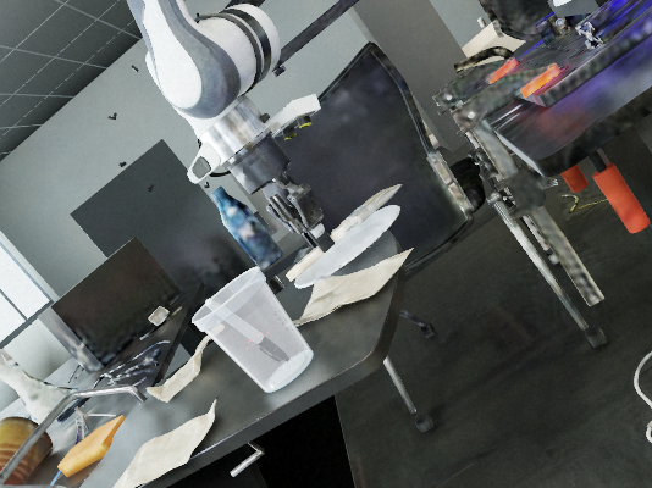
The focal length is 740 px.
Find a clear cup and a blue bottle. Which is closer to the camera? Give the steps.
Clear cup: at (236, 328), depth ≈ 75.0 cm
Blue bottle: at (258, 242), depth ≈ 300.5 cm
Compare the depths: 75.0 < 300.5
Closer to the camera: clear cup
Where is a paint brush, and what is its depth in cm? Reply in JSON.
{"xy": [379, 199], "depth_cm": 103.8}
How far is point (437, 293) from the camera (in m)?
2.907
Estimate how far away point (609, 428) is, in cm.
155.0
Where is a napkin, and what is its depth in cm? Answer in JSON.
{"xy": [150, 456], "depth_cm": 88.3}
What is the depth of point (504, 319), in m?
2.316
